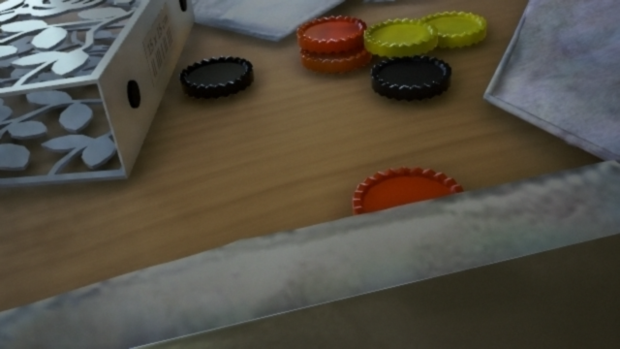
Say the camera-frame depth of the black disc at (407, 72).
I'd say 24.4 cm.
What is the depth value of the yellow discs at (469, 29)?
Somewhere near 27.6 cm.
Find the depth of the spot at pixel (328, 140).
Estimated at 21.4 cm.
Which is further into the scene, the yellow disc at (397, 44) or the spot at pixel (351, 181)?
The yellow disc at (397, 44) is deeper.
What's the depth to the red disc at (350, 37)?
Looks like 26.2 cm.
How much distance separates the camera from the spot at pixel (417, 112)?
Depth: 22.5 cm.
